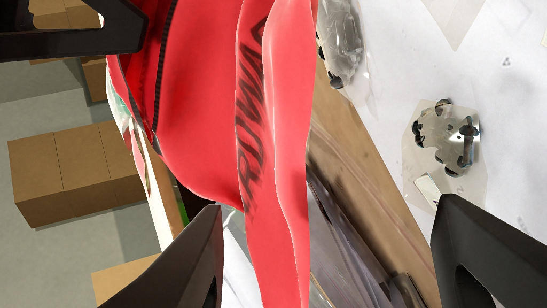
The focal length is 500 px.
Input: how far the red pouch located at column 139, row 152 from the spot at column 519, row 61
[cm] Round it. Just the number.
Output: 48
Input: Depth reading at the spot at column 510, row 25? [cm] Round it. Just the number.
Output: 23
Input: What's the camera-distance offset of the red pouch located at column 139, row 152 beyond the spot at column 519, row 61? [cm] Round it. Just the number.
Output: 39
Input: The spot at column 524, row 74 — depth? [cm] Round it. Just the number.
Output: 23
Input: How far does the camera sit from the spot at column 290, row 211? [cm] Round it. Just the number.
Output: 11
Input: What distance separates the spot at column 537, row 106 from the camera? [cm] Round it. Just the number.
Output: 23
